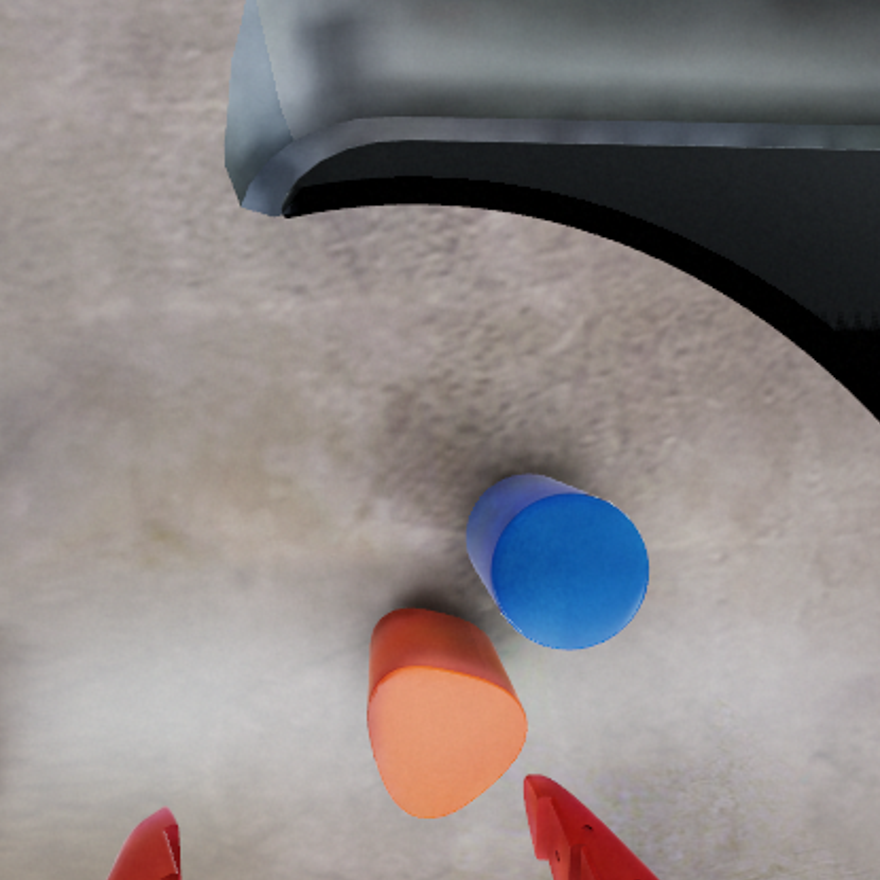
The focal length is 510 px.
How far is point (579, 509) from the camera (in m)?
0.117
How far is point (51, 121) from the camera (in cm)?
14.3
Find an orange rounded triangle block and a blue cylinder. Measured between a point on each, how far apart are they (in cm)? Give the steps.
Orange rounded triangle block: at (427, 683), depth ~ 11.8 cm
Blue cylinder: at (543, 571), depth ~ 11.7 cm
Gap in the image plane ~ 3.7 cm
Depth gap = 11.8 - 11.7 = 0.1 cm
Straight-line distance = sqrt(gap in the image plane**2 + depth gap**2) = sqrt(3.7**2 + 0.1**2) = 3.7 cm
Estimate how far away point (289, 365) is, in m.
0.148
